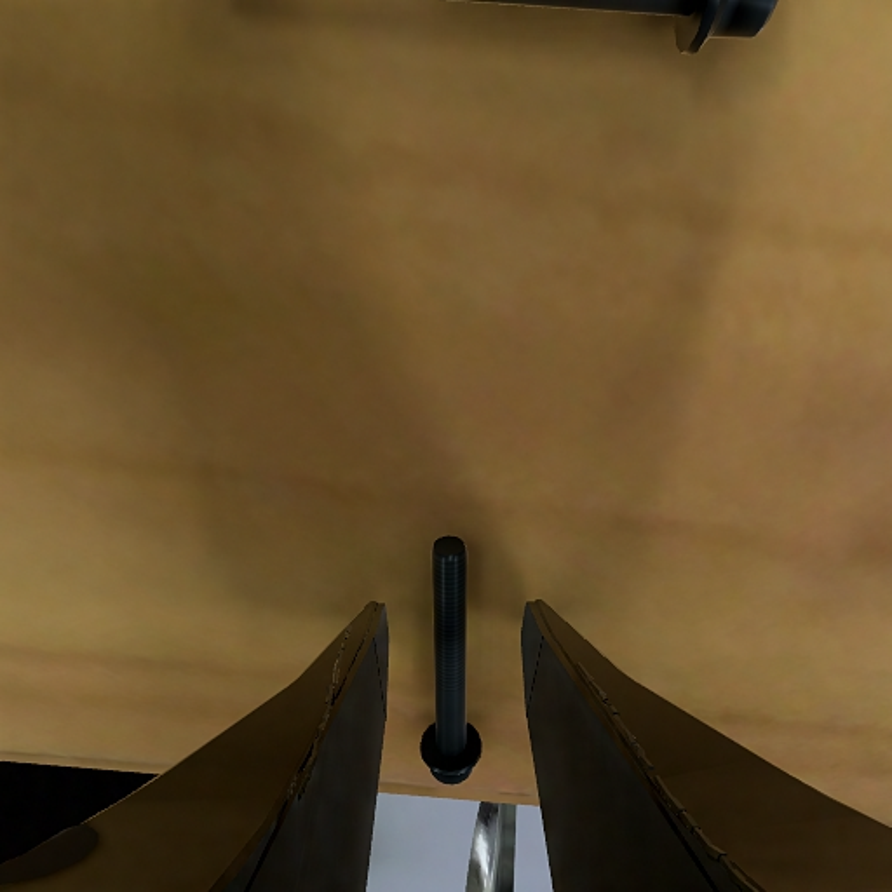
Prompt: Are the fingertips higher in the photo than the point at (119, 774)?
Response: yes

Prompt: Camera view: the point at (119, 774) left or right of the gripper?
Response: left

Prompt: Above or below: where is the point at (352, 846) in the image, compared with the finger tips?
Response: below

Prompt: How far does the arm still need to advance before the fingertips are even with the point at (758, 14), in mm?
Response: 9 millimetres

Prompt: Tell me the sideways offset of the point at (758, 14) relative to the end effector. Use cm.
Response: 2.8 centimetres to the right

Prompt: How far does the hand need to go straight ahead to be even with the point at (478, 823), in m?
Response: 0.039 metres

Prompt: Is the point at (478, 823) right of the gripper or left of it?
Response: right

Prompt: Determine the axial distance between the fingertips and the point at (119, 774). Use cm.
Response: 0.9 centimetres

